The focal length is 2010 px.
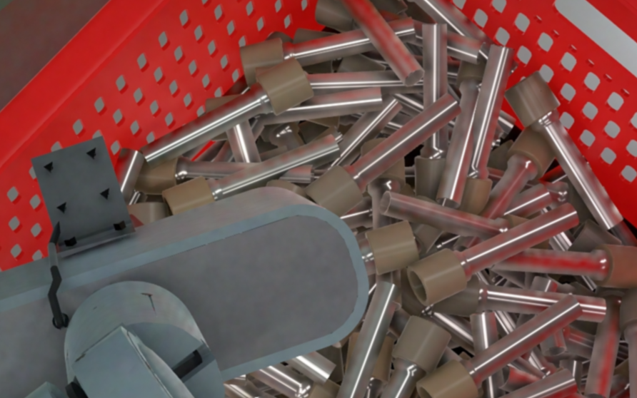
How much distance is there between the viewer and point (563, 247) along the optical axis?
1.018m

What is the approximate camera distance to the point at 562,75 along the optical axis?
3.276ft

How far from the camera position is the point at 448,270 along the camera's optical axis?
943 millimetres

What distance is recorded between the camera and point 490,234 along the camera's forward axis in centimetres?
98.0

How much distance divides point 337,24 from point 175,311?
448mm

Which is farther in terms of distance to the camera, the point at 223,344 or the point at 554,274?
the point at 554,274

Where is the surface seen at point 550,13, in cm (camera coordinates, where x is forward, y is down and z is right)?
(96.2, -8.9, 11.1)

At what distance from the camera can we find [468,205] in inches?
38.83

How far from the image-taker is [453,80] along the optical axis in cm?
100.7

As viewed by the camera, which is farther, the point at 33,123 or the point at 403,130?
the point at 403,130

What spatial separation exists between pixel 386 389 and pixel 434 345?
31 mm

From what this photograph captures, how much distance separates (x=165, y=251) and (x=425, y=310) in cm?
34.1

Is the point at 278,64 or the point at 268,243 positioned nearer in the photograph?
the point at 268,243

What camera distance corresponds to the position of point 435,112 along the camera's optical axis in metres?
0.970

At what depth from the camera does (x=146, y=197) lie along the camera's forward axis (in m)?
0.968

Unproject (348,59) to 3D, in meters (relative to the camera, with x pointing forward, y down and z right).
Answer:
(0.997, -0.069, 0.015)

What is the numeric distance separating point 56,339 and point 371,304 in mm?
325
